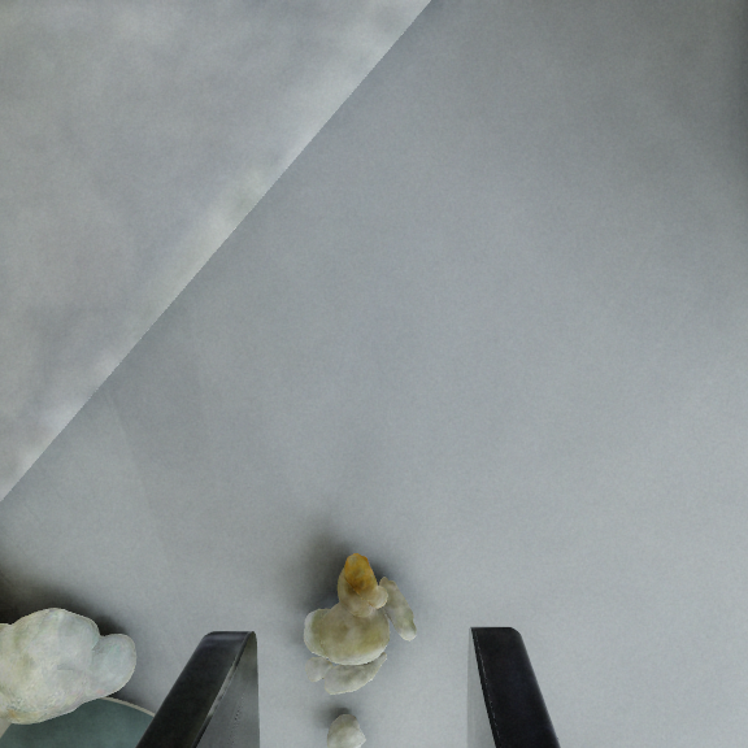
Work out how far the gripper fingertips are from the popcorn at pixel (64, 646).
About 6.5cm
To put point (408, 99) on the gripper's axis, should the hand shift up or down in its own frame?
Up
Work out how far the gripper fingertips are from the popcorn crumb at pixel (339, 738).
About 5.8cm
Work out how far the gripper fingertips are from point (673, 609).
About 7.5cm
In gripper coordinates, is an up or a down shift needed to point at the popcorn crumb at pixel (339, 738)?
Down
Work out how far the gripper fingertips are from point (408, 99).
About 8.9cm
